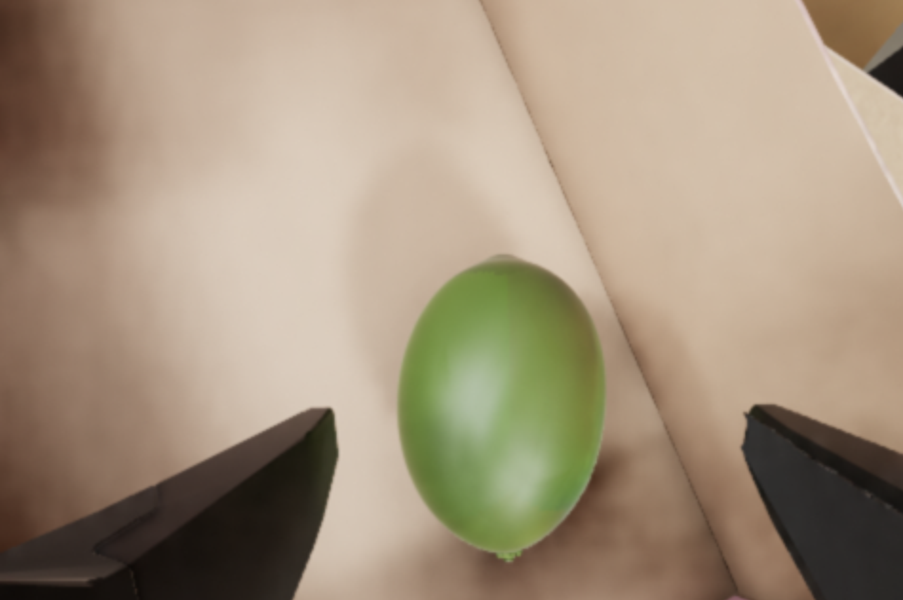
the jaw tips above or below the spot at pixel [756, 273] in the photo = below
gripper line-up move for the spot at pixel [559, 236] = 1.4 cm right, then 1.7 cm up
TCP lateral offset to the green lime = 0.9 cm left
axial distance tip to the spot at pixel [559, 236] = 11.3 cm
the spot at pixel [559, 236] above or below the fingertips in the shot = above
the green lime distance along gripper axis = 2.4 cm
